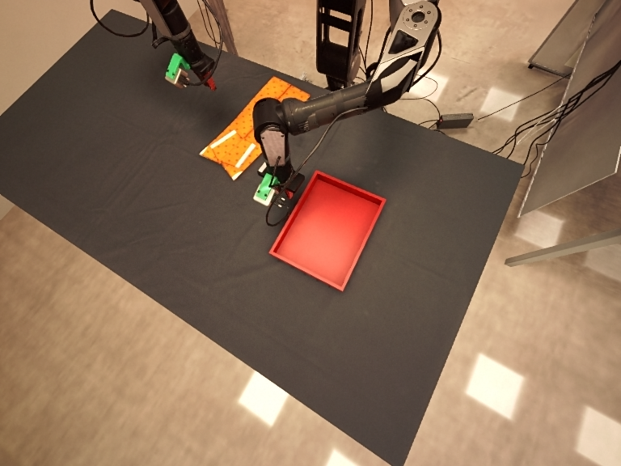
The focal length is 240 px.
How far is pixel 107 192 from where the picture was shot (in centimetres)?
81.5

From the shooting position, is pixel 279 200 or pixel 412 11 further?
pixel 279 200

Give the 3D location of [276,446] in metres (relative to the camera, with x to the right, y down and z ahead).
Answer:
(-0.186, 1.159, 1.310)

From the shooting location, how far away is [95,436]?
54.68 inches

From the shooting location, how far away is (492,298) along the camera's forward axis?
1446 millimetres

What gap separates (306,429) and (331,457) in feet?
0.574

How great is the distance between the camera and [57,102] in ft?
3.131

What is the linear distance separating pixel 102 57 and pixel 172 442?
1.934 meters

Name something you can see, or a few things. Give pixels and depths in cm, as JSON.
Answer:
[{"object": "box", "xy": [344, 230], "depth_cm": 70.9}]

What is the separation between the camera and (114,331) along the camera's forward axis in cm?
155.5

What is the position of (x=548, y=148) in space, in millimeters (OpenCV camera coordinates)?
(1216, -431, 1234)

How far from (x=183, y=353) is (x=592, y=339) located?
2.360 meters

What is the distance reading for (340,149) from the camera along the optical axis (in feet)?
2.610

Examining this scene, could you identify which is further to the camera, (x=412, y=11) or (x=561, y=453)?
(x=561, y=453)

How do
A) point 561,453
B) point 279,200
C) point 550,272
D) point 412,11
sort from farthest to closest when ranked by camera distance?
1. point 550,272
2. point 561,453
3. point 279,200
4. point 412,11

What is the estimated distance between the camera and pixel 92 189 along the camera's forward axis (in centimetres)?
82.2

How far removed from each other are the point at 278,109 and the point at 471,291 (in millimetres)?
644

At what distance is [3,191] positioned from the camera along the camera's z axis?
0.848 metres
